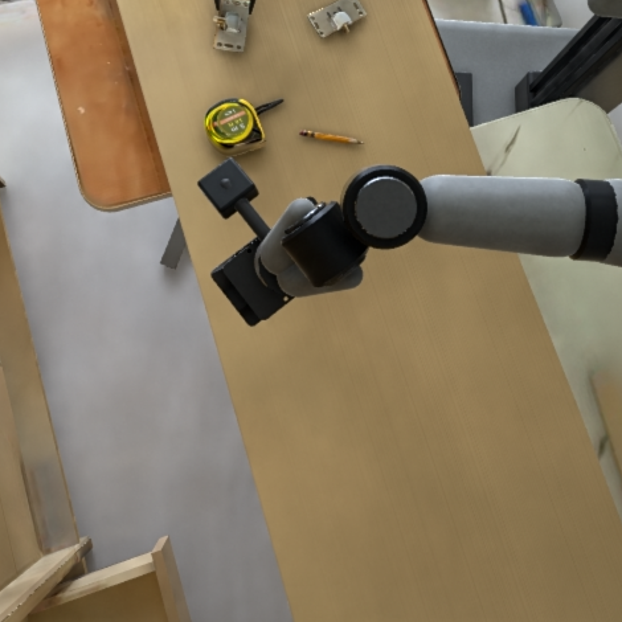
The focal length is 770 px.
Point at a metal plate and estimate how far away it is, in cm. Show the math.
Pixel: (226, 28)
Endpoints: (216, 21), (247, 26)
Size in the image = √((247 − 216)² + (26 − 21)²) = 31 px
Physical size ≈ 4.1 cm
Distance = focal length × physical size / size in the image = 770 × 4.1 / 31 = 101.8 cm
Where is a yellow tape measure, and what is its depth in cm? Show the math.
Pixel: (242, 135)
Endpoints: (244, 100), (244, 153)
Size in the image = 153 − 100 = 53 px
Physical size ≈ 6.4 cm
Distance = focal length × physical size / size in the image = 770 × 6.4 / 53 = 93.0 cm
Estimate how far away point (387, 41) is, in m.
1.026
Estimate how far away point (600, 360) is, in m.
0.959
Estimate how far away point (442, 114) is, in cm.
100.5
